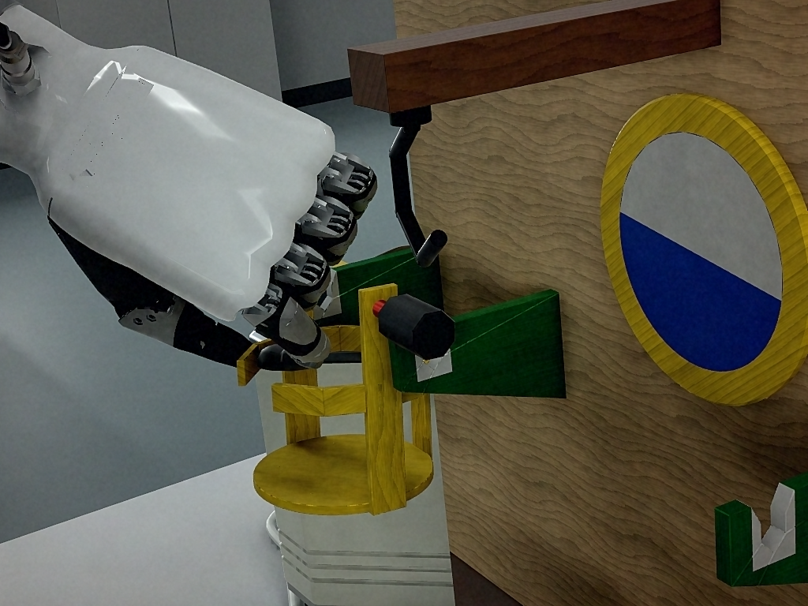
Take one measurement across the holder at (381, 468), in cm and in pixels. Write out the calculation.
Physical size ≈ 9.2 cm
Edges: (336, 515), (373, 286)
Size in the image = √((373 − 336)² + (515 − 286)²) = 232 px
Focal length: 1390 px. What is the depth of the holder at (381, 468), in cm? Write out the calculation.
Depth = focal length × physical size ÷ size in the image = 1390 × 9.2 ÷ 232 = 55.1 cm
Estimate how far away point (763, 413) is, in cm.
45.1
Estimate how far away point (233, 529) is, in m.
0.950
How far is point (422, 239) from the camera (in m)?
0.407
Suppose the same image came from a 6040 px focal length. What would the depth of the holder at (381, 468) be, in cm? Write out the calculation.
Depth = focal length × physical size ÷ size in the image = 6040 × 9.2 ÷ 232 = 239.5 cm
